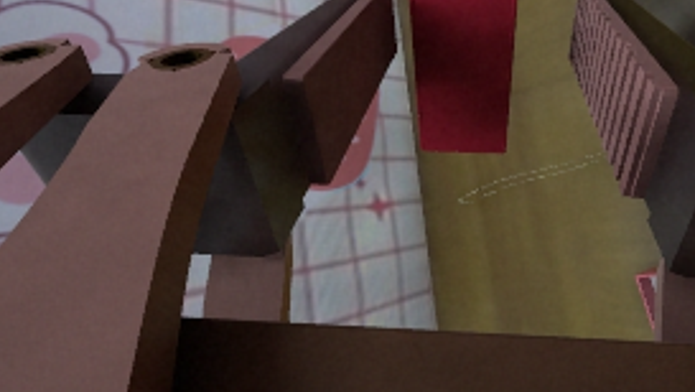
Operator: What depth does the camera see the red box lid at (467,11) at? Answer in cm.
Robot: Roughly 8.3 centimeters.
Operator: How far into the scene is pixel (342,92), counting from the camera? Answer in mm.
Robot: Roughly 71 millimeters.
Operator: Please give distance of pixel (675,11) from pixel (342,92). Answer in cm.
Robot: Roughly 20.8 centimeters.
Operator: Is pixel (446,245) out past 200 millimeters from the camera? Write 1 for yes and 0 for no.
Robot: 1
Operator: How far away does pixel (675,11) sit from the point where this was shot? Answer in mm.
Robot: Roughly 162 millimeters.
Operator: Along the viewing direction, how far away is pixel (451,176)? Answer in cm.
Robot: Roughly 34.3 centimeters.
